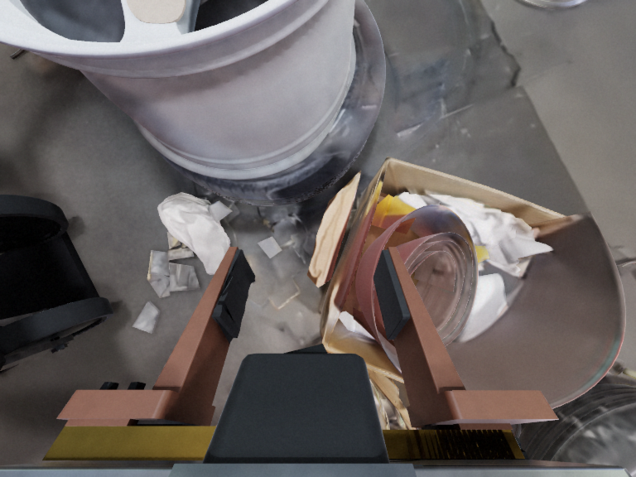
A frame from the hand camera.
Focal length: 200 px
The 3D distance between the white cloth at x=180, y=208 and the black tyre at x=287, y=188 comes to 0.232 m.
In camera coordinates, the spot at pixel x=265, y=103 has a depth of 0.269 m.
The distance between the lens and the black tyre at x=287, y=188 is 0.424 m.
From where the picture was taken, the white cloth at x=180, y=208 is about 0.426 m away.
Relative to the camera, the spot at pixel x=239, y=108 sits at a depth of 0.262 m.
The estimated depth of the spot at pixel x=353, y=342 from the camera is 0.384 m.
